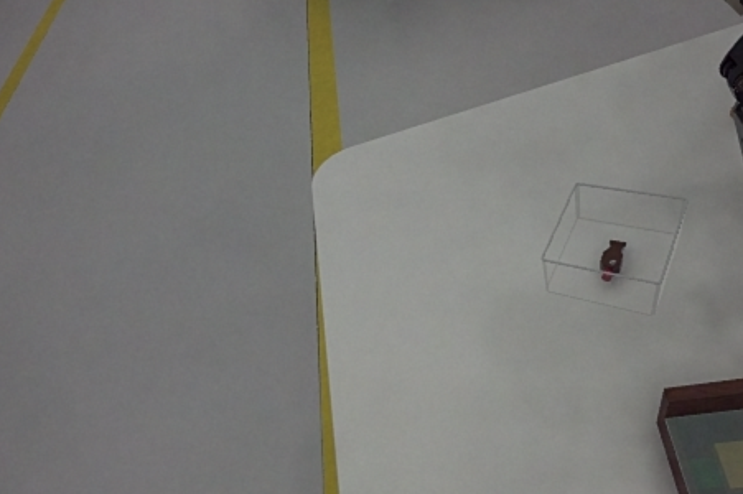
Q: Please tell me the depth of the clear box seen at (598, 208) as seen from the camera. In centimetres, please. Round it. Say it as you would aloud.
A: fifty centimetres
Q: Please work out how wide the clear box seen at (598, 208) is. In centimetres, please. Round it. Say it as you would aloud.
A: nine centimetres
